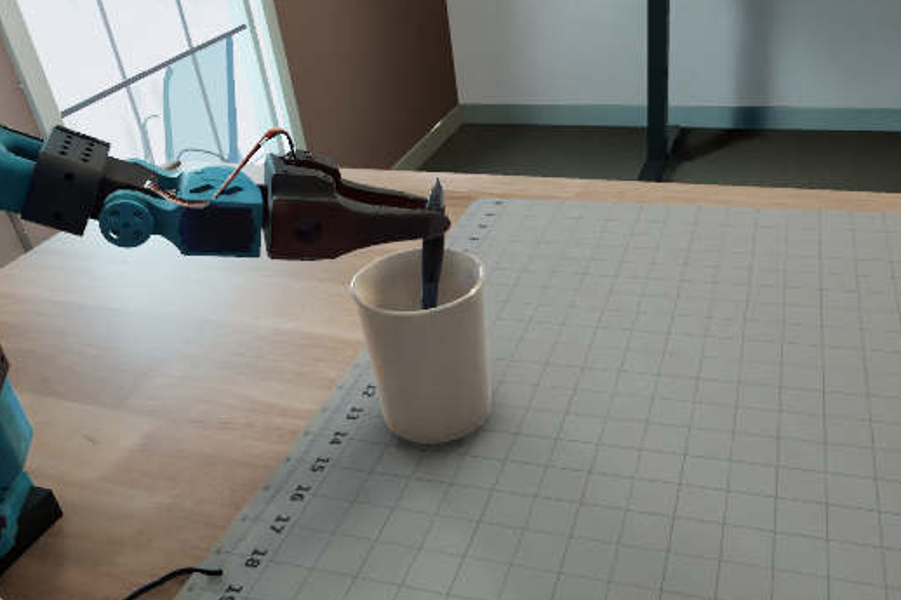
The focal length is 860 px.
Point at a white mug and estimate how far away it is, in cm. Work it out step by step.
Pixel: (423, 357)
Edges: (416, 248), (426, 443)
Apparent size = sqrt((426 - 416)**2 + (443 - 248)**2) = 195 px
Actual size ~ 12.1 cm
Depth = focal length * actual size / apparent size = 860 * 12.1 / 195 = 53.4 cm
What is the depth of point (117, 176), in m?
0.422
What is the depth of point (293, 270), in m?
0.751
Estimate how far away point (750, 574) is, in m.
0.419
